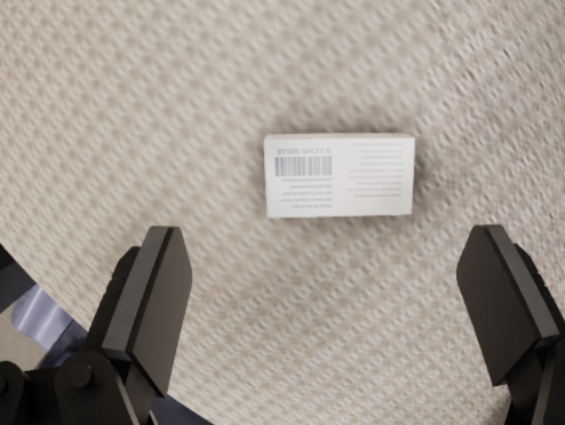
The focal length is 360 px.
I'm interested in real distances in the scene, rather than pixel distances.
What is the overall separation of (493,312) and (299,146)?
8.4cm

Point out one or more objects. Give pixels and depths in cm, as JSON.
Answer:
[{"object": "small white box", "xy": [352, 165], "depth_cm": 12.9}]

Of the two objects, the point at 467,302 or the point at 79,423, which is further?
the point at 467,302

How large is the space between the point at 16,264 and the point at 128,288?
0.895 ft

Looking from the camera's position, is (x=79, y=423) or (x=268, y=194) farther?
(x=268, y=194)

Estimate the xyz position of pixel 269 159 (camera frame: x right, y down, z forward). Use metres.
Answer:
(-0.005, -0.019, 0.130)

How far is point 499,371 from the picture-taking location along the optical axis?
68 mm

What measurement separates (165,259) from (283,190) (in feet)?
0.21

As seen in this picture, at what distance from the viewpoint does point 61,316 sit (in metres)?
0.61

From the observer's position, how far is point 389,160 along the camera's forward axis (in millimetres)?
128

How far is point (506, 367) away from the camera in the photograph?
6.6cm

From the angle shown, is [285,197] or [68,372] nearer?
[68,372]

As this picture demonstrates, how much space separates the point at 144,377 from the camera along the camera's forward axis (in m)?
0.07

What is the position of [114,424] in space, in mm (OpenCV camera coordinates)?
(-27, 34, 47)

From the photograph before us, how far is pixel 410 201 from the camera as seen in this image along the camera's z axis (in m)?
0.13

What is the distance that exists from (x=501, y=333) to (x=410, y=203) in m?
0.07

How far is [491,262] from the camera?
3.01 inches

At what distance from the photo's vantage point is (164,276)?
7.7cm
